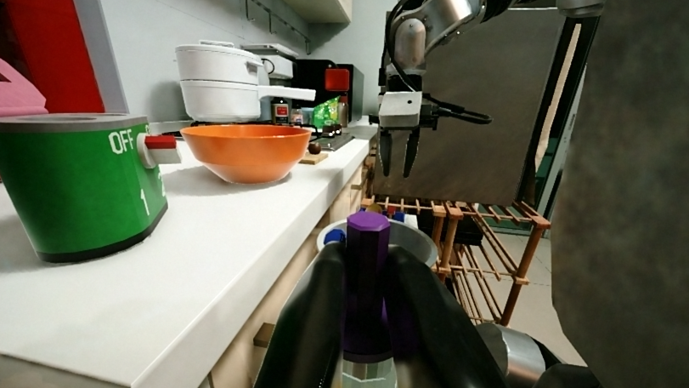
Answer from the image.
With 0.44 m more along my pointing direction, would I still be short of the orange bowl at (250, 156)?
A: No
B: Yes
A
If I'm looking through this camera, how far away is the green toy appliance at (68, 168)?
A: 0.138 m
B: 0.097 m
A
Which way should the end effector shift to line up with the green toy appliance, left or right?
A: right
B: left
B
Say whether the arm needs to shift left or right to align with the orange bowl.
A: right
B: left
B
